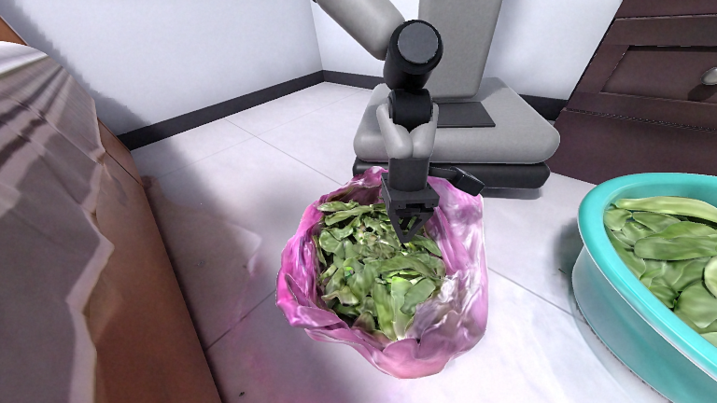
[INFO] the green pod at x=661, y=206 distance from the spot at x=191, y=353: 0.768m
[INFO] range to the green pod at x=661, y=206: 0.312m
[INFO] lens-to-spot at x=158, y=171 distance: 0.898m
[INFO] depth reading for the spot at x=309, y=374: 0.346m
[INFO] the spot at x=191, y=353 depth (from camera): 0.348m
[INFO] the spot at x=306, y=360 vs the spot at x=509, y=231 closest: The spot at x=306, y=360
